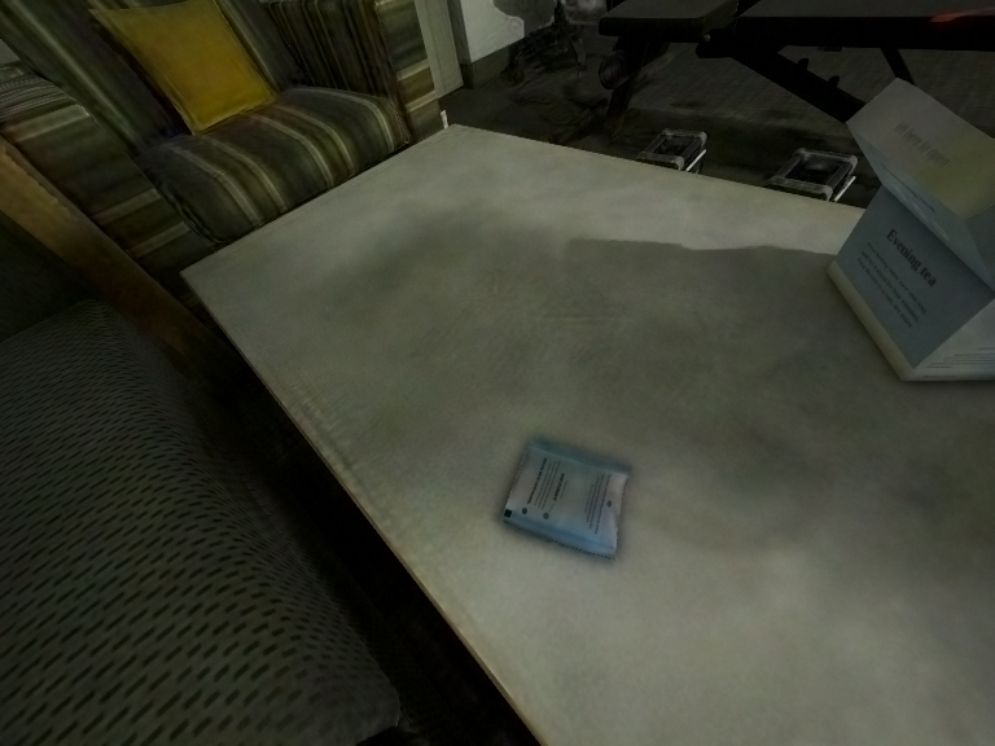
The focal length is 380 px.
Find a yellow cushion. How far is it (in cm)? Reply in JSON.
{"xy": [187, 61], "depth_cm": 93.6}
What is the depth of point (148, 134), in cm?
100.7
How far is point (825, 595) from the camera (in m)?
0.207
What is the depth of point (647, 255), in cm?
40.7
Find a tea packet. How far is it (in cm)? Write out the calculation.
Pixel: (549, 483)
Opposite edges: (515, 479), (620, 512)
Apparent size = √((620 − 515)² + (512 − 479)²) = 110 px
True size ≈ 7.3 cm
Depth = focal length × true size / apparent size = 380 × 7.3 / 110 = 25.2 cm
